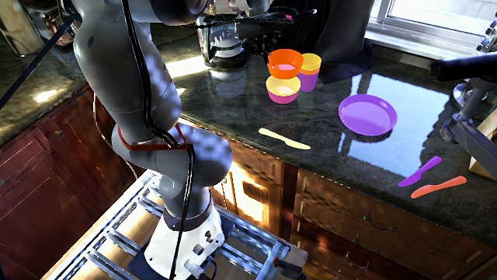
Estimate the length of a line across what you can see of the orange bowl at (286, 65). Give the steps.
Real size ≈ 11.5 cm
Edges: (267, 64), (302, 64)
Size in pixels = 302 - 267 = 35 px
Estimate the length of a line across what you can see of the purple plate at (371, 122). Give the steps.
Real size ≈ 18.7 cm
Edges: (338, 107), (396, 122)
Size in pixels = √((396 - 338)² + (122 - 107)²) = 60 px
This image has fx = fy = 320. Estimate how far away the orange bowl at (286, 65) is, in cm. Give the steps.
Depth = focal length · real size / size in pixels = 320 · 11.5 / 35 = 105.1 cm
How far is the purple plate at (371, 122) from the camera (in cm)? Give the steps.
Depth = focal length · real size / size in pixels = 320 · 18.7 / 60 = 99.7 cm
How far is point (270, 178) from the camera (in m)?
1.148
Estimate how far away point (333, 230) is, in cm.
118.0
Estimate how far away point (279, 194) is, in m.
1.199
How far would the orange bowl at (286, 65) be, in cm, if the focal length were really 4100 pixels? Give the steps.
Depth = focal length · real size / size in pixels = 4100 · 11.5 / 35 = 1347.1 cm
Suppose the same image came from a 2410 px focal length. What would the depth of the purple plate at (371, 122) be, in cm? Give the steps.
Depth = focal length · real size / size in pixels = 2410 · 18.7 / 60 = 751.1 cm
